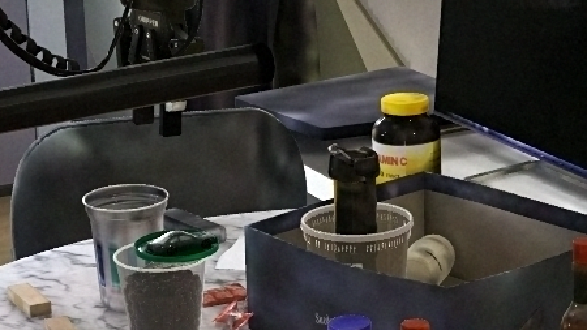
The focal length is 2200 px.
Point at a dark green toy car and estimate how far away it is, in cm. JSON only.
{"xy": [171, 245], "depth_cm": 221.7}
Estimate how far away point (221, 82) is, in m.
1.437
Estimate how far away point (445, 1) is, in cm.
346.0
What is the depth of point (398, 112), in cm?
261.0
